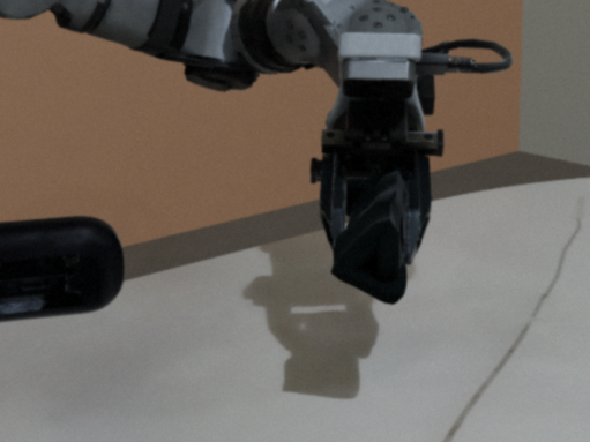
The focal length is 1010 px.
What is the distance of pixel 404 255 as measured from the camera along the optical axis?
22.88 inches

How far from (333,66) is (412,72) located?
0.135 meters

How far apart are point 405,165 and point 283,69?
197 mm

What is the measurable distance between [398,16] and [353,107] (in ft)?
0.314

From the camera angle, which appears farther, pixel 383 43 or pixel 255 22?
pixel 255 22

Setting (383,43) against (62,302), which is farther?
(383,43)

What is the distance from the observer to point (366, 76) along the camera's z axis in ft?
1.880

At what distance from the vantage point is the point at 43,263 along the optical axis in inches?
15.91

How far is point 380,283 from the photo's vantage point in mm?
532

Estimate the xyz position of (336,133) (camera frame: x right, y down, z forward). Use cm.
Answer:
(2.6, -5.4, 62.4)

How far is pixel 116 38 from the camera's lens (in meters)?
0.793

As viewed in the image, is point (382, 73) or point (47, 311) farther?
point (382, 73)

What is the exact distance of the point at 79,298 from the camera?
0.410m

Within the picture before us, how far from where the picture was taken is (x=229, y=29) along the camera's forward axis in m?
0.807

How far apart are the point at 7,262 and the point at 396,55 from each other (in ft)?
0.875

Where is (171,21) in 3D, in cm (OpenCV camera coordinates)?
(-9.8, -15.9, 79.9)

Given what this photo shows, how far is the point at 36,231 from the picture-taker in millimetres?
394
